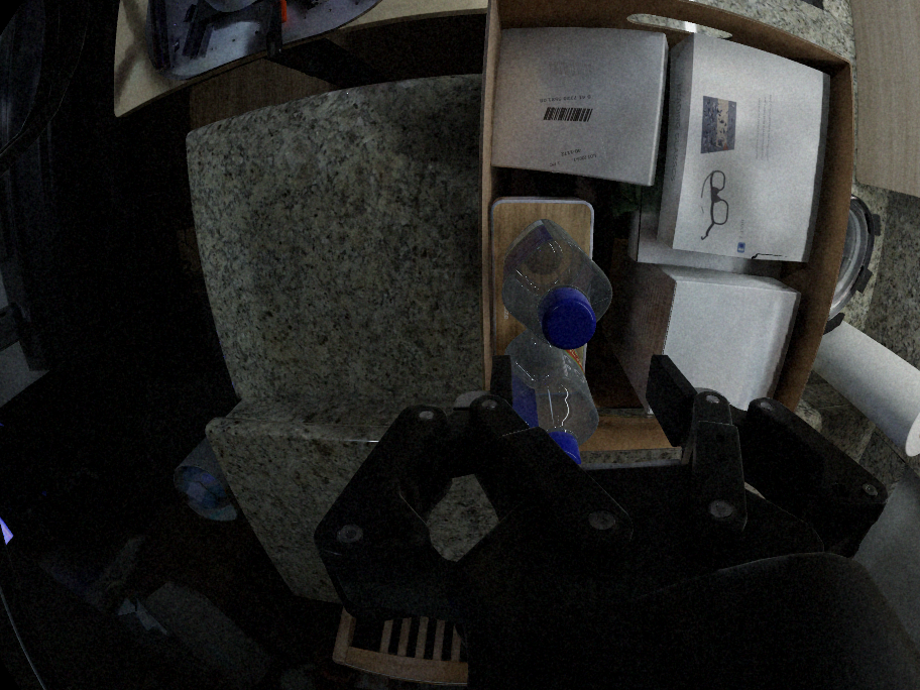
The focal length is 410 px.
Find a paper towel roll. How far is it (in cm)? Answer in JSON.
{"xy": [861, 368], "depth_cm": 45.1}
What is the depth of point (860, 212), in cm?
40.0
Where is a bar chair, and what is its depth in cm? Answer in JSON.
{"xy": [390, 664], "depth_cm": 76.7}
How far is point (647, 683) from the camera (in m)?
0.029
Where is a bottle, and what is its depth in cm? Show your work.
Location: (531, 261)
Opposite edges: (516, 319), (584, 251)
Span in the image = sqrt((584 - 516)^2 + (319 - 251)^2) = 96 px
Real span ≈ 6.2 cm
Depth = focal length * real span / span in the image = 410 * 6.2 / 96 = 26.5 cm
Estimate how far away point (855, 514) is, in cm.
6.8
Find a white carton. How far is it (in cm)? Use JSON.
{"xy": [734, 140], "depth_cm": 27.6}
